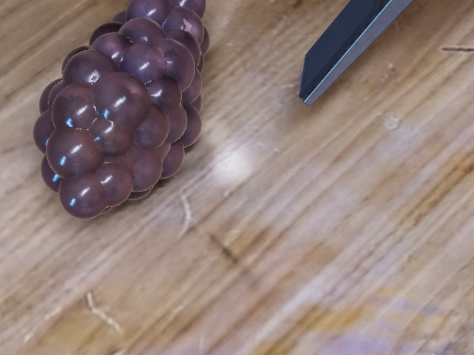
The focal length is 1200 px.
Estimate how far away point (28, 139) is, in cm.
52.7
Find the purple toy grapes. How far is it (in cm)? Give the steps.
Pixel: (119, 118)
Edges: (89, 39), (188, 146)
Span in the image = √((188 − 89)² + (146 − 39)²) = 146 px
Actual span ≈ 6.1 cm
Distance = focal length × actual span ÷ span in the image = 1200 × 6.1 ÷ 146 = 50.1 cm
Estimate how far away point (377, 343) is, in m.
0.501
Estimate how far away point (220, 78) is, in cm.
55.4
